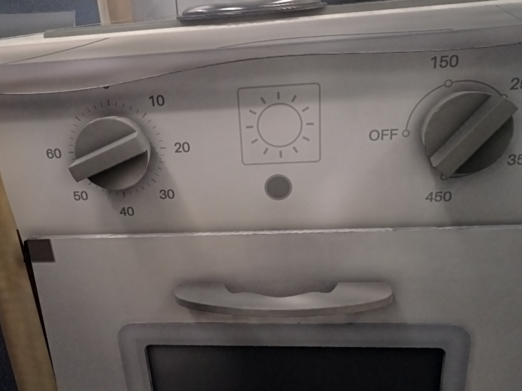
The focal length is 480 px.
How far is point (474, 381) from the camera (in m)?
0.305
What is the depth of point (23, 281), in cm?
32.3
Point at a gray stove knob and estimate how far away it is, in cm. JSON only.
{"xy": [116, 164], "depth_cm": 26.7}
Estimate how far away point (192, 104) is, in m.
0.264
